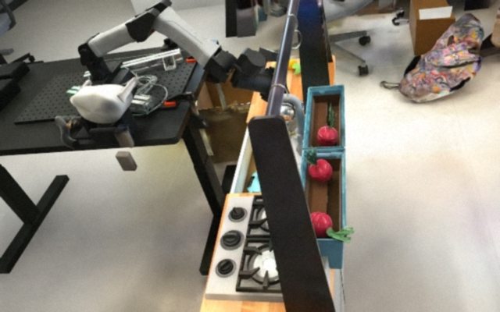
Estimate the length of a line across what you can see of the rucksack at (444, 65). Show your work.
Physical span ≈ 53.0 cm
Edge pixels: (406, 97), (484, 33)
Span in pixels = √((484 − 406)² + (97 − 33)²) = 101 px
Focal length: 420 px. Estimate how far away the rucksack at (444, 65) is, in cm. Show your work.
Depth = focal length × physical span / span in pixels = 420 × 53.0 / 101 = 220.4 cm
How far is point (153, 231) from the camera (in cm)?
190.5
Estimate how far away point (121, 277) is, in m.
1.746
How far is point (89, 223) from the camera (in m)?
2.033
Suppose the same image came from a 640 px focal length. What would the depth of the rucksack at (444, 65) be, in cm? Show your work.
Depth = focal length × physical span / span in pixels = 640 × 53.0 / 101 = 335.8 cm
